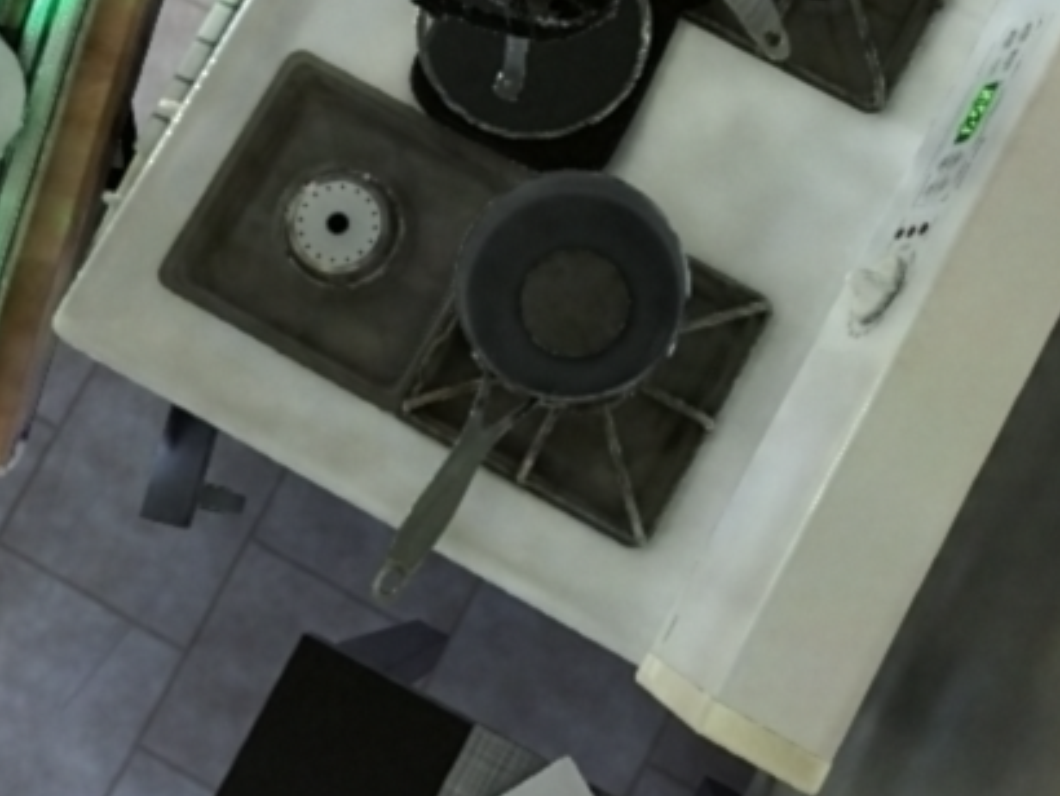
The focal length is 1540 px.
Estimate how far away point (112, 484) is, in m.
2.098
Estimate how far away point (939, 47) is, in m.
1.236
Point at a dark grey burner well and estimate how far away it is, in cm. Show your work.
Location: (228, 228)
Edge pixels: (272, 348), (409, 106)
Apparent size = √((409 − 272)² + (348 − 106)²) = 278 px
Actual size ≈ 22.1 cm
Distance from the camera = focal length × actual size / apparent size = 1540 × 22.1 / 278 = 122.4 cm
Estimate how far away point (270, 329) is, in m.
1.218
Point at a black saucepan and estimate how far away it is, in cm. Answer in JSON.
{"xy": [497, 251], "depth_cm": 117.3}
